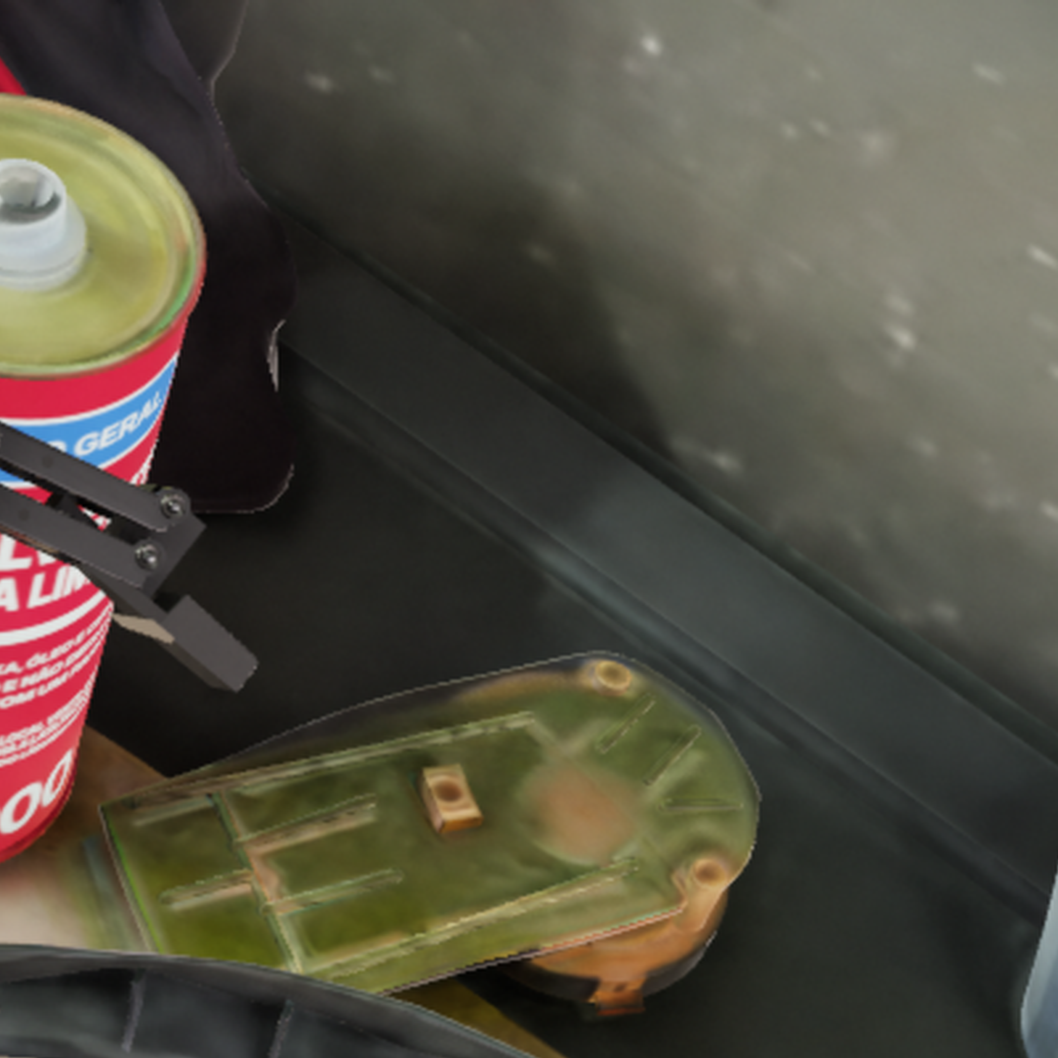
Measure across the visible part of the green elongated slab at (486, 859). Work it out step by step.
Real span ≈ 16.6 cm
Opposite edges: (140, 933), (758, 801)
Span in pixels = sqrt((758 - 140)^2 + (933 - 801)^2) = 632 px
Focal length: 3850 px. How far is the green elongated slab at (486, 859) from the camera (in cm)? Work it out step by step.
Distance from the camera = focal length * real span / span in pixels = 3850 * 16.6 / 632 = 101.1 cm
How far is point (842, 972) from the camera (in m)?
1.022
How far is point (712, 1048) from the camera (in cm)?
99.2
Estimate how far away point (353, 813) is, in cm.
96.5
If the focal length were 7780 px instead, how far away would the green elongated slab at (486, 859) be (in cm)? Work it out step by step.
Distance from the camera = focal length * real span / span in pixels = 7780 * 16.6 / 632 = 204.3 cm
